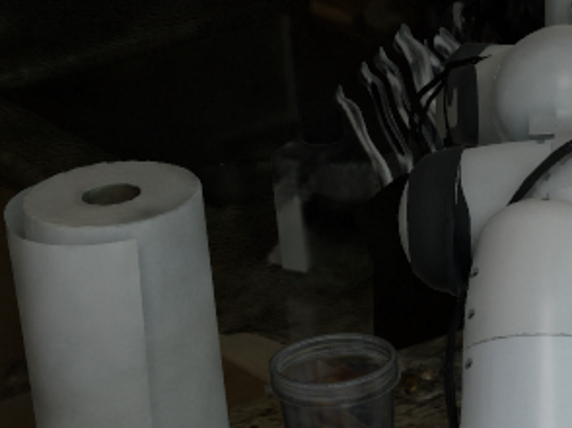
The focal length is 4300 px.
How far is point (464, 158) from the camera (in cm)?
299.2
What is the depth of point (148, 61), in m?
4.911
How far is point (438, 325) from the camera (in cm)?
385.3
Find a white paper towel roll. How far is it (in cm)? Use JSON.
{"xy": [148, 304], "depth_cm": 332.5}
